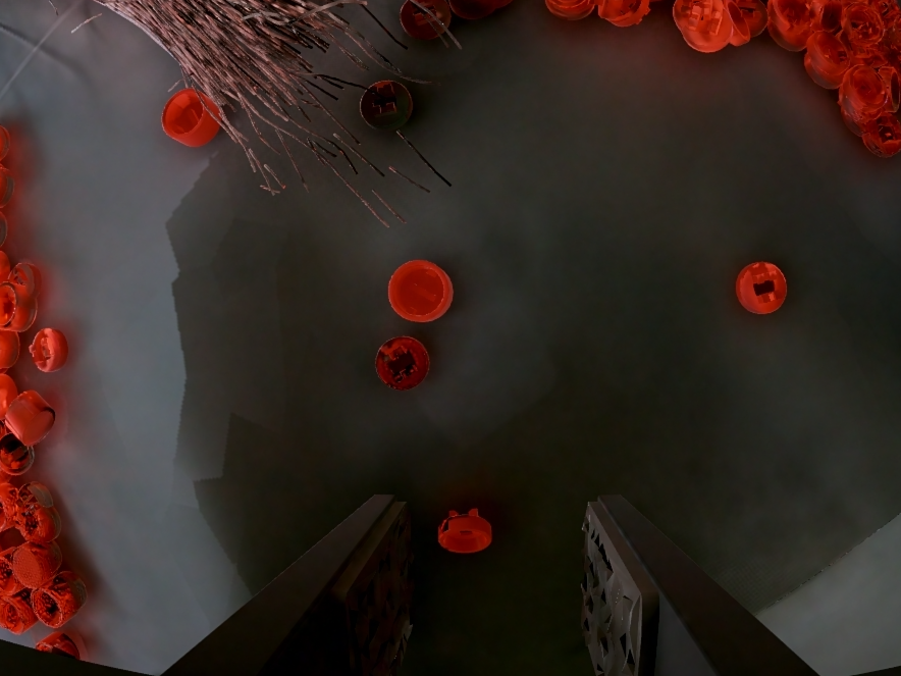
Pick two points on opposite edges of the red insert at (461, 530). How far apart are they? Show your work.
Physical span ≈ 1.3 cm
Edges: (438, 530), (491, 530)
Span in pixels = 491 - 438 = 53 px
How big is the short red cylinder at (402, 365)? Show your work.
Physical span ≈ 1.3 cm
Edges: (402, 336), (402, 390)
Span in pixels = 390 - 336 = 54 px
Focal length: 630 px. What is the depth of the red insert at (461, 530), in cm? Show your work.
Depth = focal length · physical span / span in pixels = 630 · 1.3 / 53 = 15.5 cm
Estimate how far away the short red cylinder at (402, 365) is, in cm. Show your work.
Depth = focal length · physical span / span in pixels = 630 · 1.3 / 54 = 15.2 cm
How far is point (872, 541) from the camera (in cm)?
15.8
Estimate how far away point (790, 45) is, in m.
0.140
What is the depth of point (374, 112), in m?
0.142
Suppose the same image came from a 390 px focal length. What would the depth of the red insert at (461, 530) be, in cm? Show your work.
Depth = focal length · physical span / span in pixels = 390 · 1.3 / 53 = 9.6 cm
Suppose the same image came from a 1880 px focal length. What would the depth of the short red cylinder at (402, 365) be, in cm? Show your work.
Depth = focal length · physical span / span in pixels = 1880 · 1.3 / 54 = 45.3 cm
